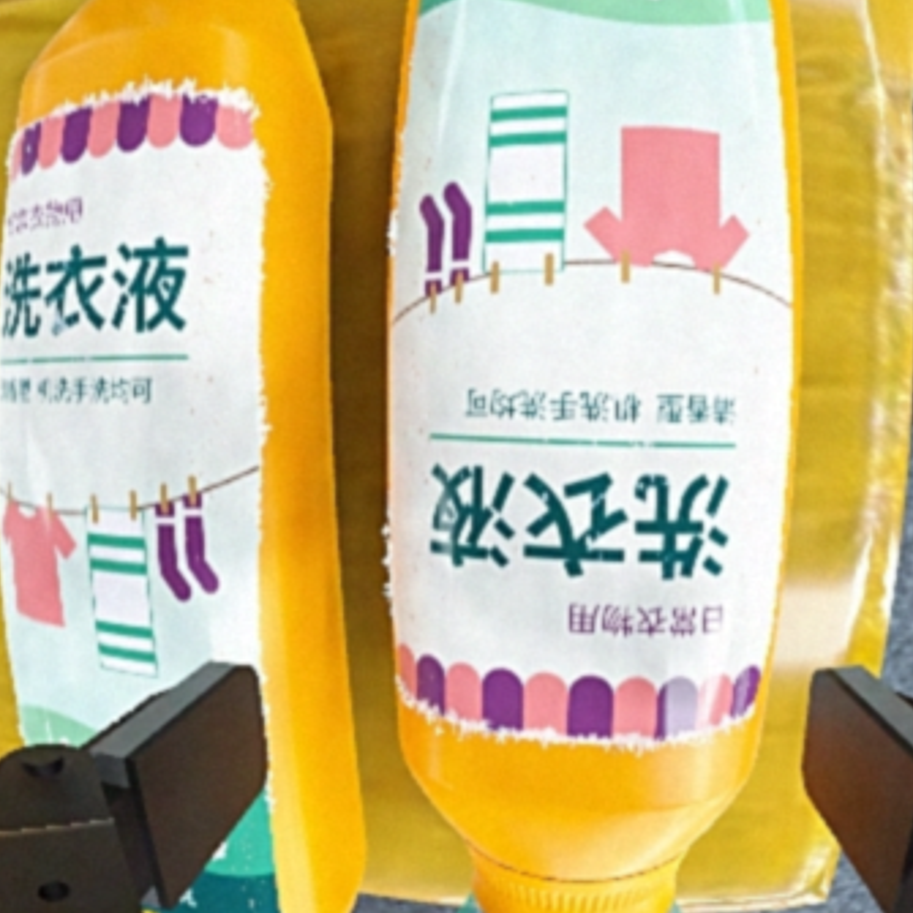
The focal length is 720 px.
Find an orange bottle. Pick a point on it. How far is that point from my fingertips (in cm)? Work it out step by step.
Where the fingertips would meet: pixel (533, 722), depth ≈ 10.5 cm
Orange bottle: pixel (581, 219), depth ≈ 12.1 cm
Forward = object depth − fingertip depth = 12.1 − 10.5 = 1.6 cm
Right of the fingertips ≈ 0.8 cm
Down from the fingertips ≈ -8.1 cm
Total distance = √(forward² + right² + down²) = √(1.6² + 0.8² + (-8.1)²) = 8.3 cm
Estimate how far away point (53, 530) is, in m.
0.121
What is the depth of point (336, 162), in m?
0.190
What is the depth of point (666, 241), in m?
0.120
